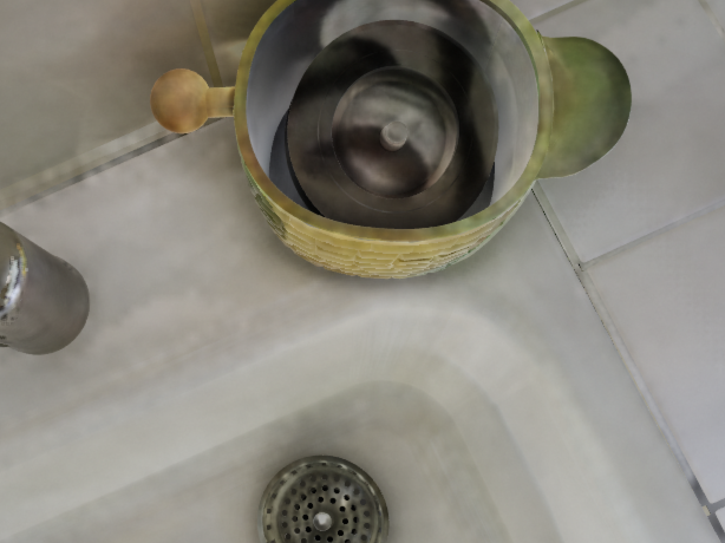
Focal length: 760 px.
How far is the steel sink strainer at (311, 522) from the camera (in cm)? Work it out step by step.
True size: about 8.3 cm
Edges: (257, 522), (389, 522)
Apparent size = 389 - 257 = 132 px
Distance = focal length * true size / apparent size = 760 * 8.3 / 132 = 47.8 cm
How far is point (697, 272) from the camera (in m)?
0.322
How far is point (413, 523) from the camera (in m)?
0.502
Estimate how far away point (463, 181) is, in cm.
27.9
